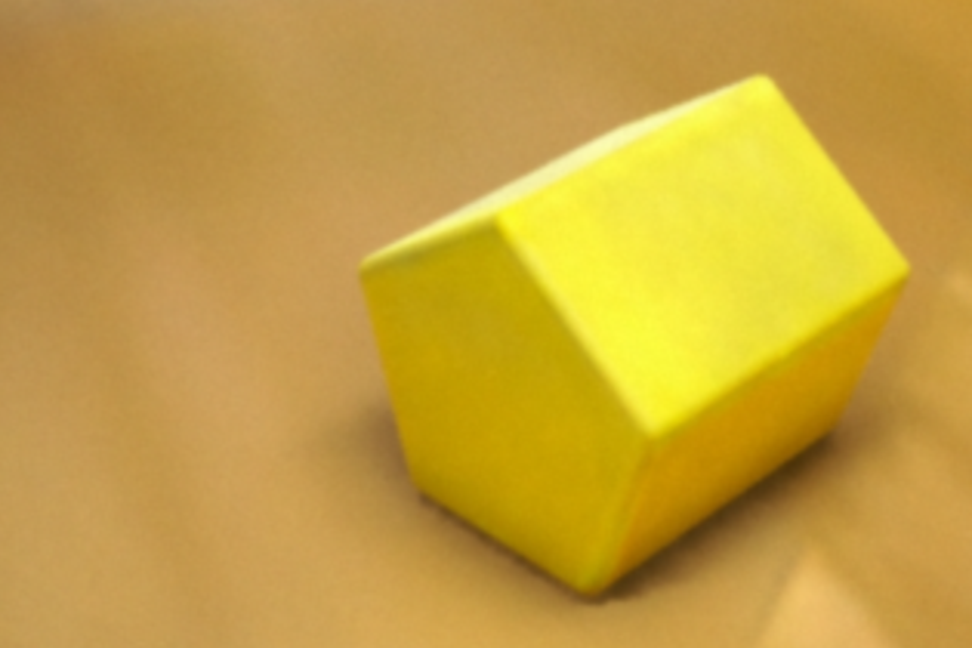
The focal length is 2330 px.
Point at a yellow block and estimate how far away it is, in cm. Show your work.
Position in the image: (544, 356)
Edges: (410, 475), (842, 174)
Size in the image = sqrt((842 - 410)^2 + (475 - 174)^2) = 527 px
Physical size ≈ 5.4 cm
Depth = focal length * physical size / size in the image = 2330 * 5.4 / 527 = 23.9 cm
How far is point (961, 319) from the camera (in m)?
0.273
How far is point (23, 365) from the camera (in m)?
0.260
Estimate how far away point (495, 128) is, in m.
0.309
